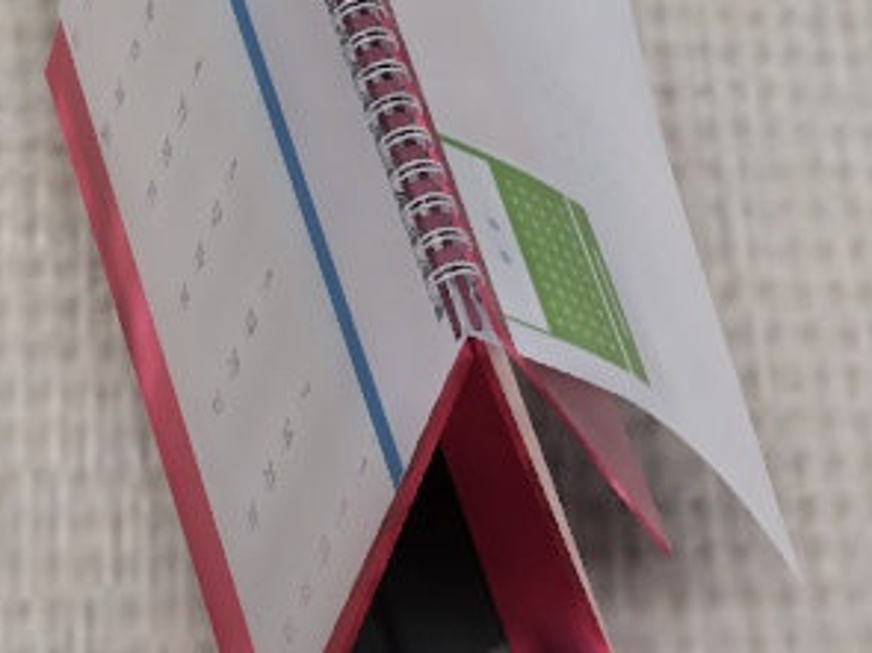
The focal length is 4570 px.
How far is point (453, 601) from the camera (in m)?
0.979
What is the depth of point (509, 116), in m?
0.926
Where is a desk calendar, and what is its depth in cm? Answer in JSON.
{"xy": [279, 45], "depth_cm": 93.7}
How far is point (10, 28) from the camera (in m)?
1.092
